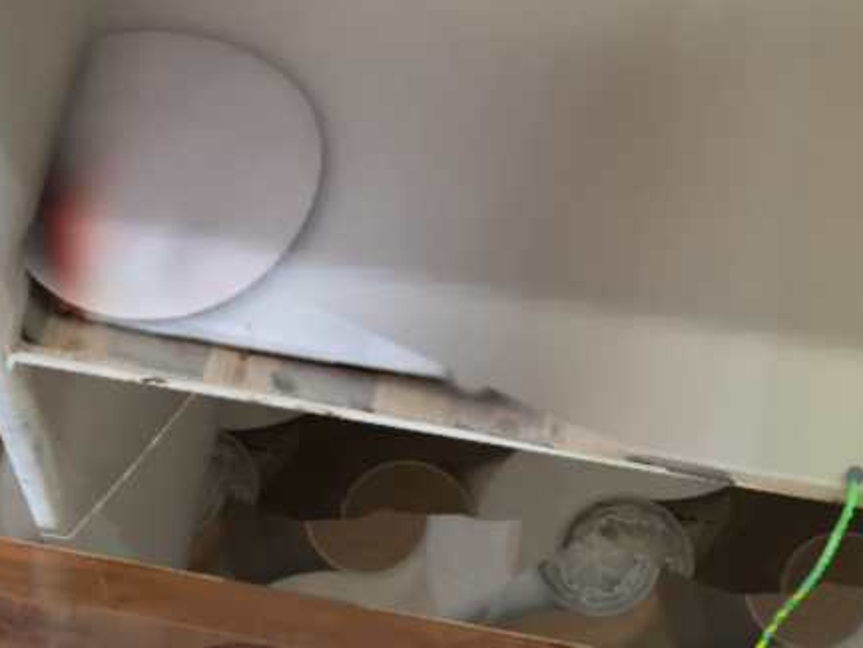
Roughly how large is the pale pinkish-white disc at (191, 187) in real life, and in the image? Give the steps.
Actual size ≈ 11.6 cm
Edges: (55, 146), (303, 221)
Apparent size = √((303 − 55)² + (221 − 146)²) = 259 px
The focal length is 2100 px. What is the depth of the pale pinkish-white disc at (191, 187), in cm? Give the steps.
Depth = focal length × actual size ÷ apparent size = 2100 × 11.6 ÷ 259 = 94.1 cm
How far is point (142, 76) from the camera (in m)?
0.95
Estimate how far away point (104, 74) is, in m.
0.95
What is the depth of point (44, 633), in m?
1.08
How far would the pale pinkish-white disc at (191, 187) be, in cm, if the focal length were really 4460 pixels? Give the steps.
Depth = focal length × actual size ÷ apparent size = 4460 × 11.6 ÷ 259 = 199.8 cm
